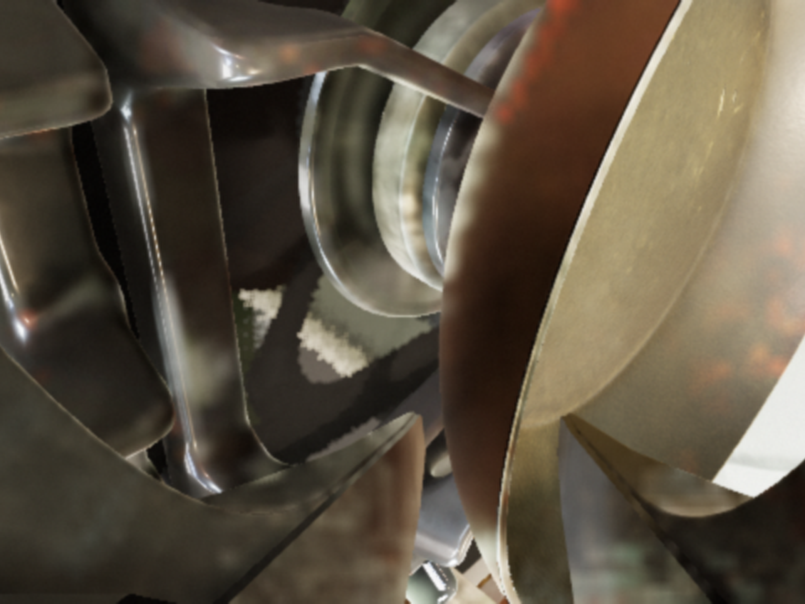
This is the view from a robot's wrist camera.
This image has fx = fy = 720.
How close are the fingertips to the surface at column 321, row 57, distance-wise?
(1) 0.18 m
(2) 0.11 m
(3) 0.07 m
3
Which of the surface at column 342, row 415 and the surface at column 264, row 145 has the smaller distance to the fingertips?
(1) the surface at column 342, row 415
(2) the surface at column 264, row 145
2
